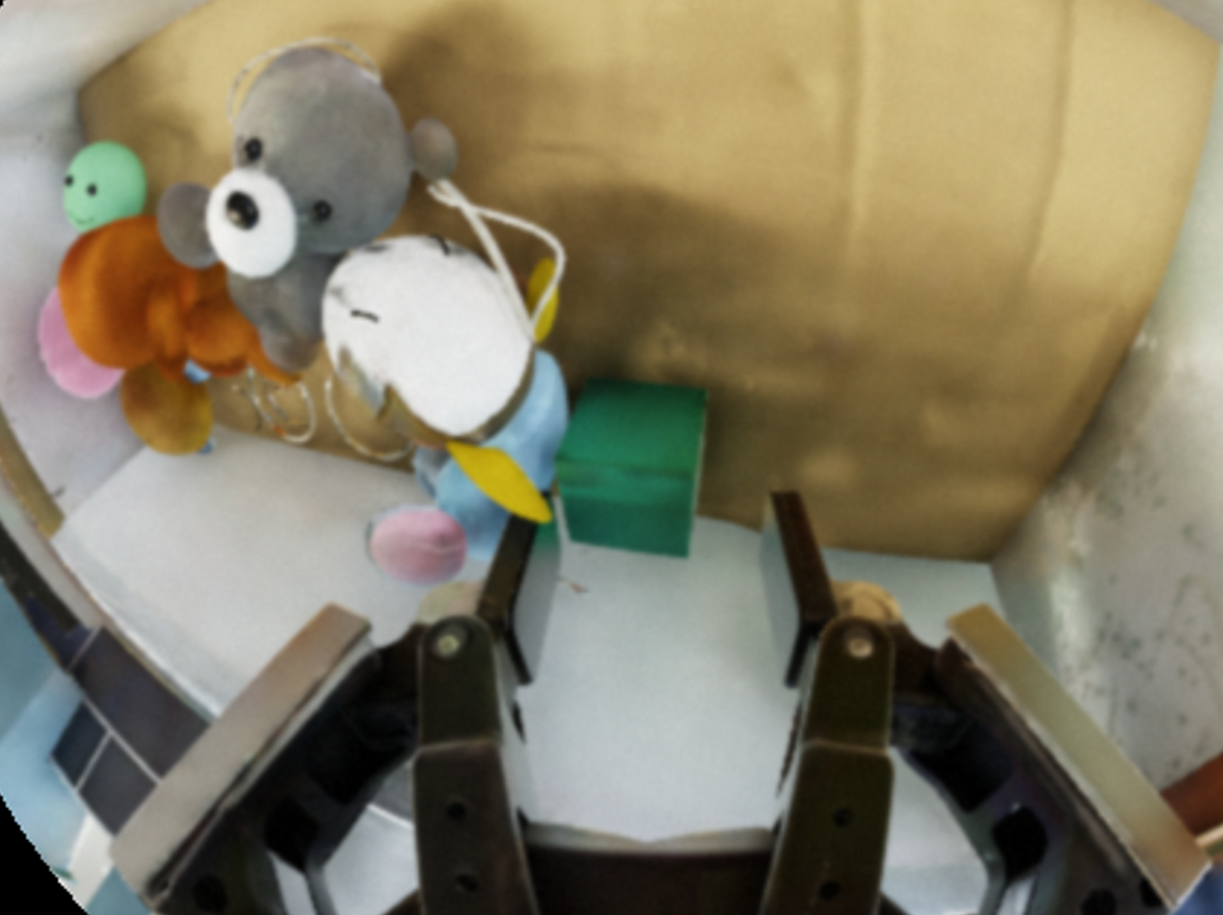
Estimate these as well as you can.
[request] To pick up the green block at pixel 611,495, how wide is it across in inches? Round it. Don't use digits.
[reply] One inch.
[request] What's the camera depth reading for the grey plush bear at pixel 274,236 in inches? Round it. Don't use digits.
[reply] Three inches.
